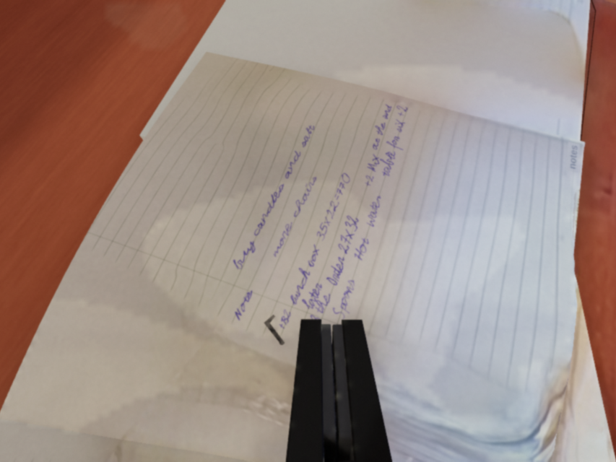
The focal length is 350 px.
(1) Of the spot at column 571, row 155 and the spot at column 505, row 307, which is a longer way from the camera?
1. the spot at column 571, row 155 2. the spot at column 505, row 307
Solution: 1
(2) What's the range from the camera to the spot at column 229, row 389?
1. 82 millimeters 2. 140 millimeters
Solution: 2
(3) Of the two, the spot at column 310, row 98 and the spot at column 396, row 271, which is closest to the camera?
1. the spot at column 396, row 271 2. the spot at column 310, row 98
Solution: 1
